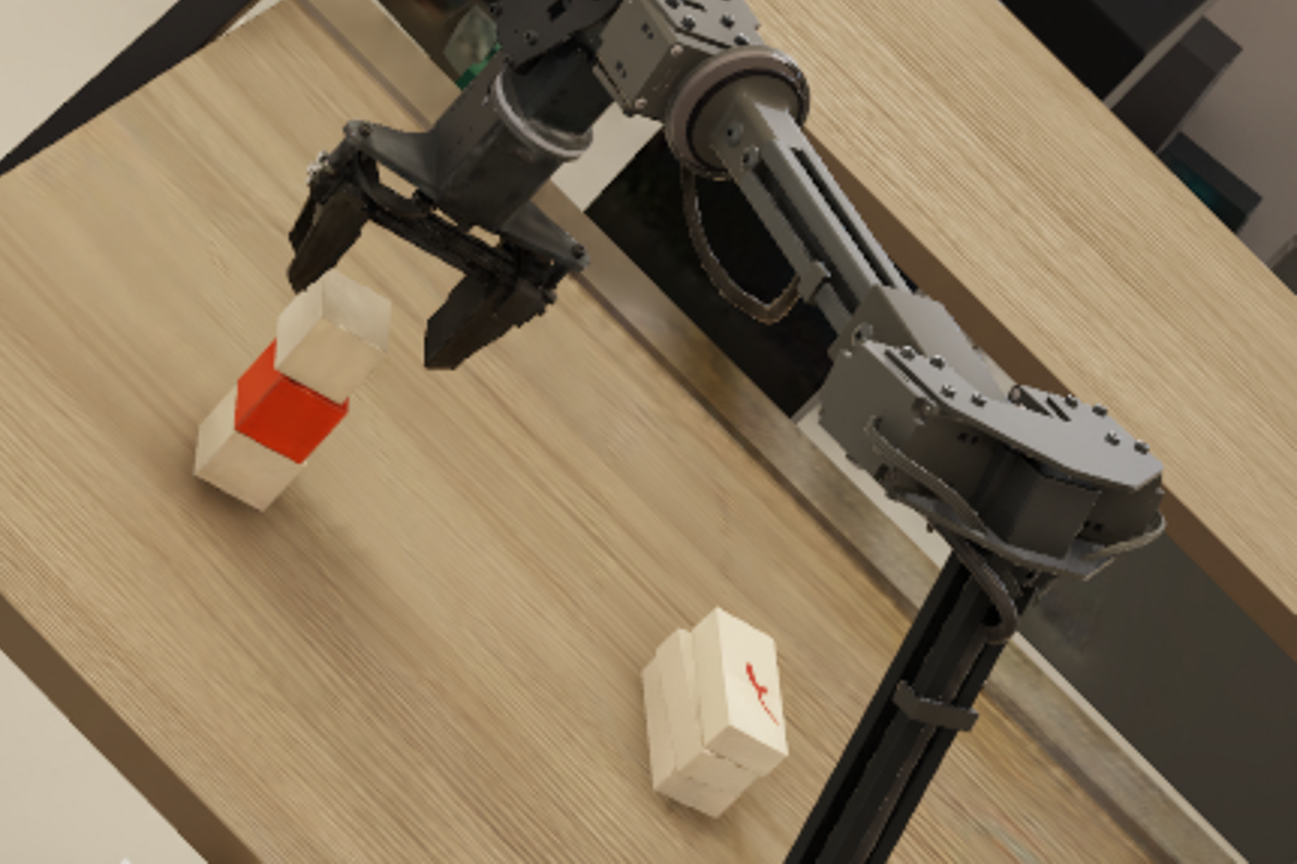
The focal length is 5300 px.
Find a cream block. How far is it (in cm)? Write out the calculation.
Pixel: (344, 314)
Opposite edges: (305, 385), (360, 283)
Size in the image = √((360 − 305)² + (385 − 283)²) = 116 px
True size ≈ 4.2 cm
Depth = focal length × true size ÷ size in the image = 5300 × 4.2 ÷ 116 = 191.9 cm
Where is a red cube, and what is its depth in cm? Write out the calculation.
Pixel: (299, 416)
Opposite edges: (244, 374), (322, 439)
Size in the image = √((322 − 244)² + (439 − 374)²) = 102 px
True size ≈ 3.9 cm
Depth = focal length × true size ÷ size in the image = 5300 × 3.9 ÷ 102 = 202.6 cm
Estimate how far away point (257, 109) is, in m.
2.101
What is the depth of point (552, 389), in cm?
209.7
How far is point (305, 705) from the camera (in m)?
1.873
